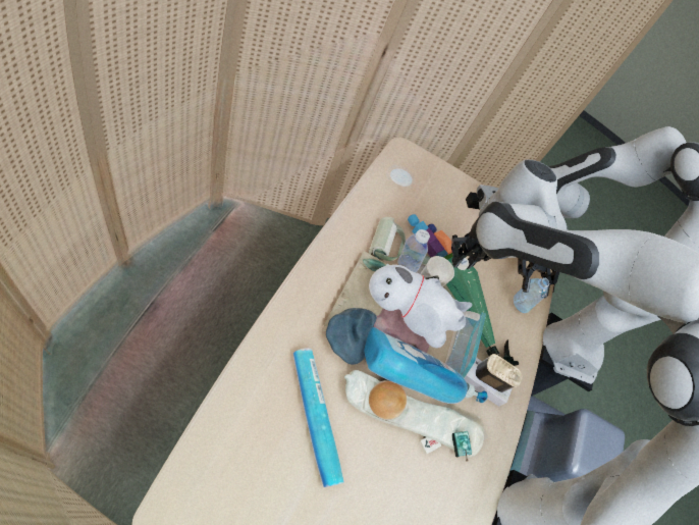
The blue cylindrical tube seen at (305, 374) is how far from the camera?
34.4 inches
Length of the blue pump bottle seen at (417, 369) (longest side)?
9.7 inches
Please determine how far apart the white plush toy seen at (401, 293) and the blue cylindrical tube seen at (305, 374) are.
10.7 inches
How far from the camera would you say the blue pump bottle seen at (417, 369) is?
34.6 inches
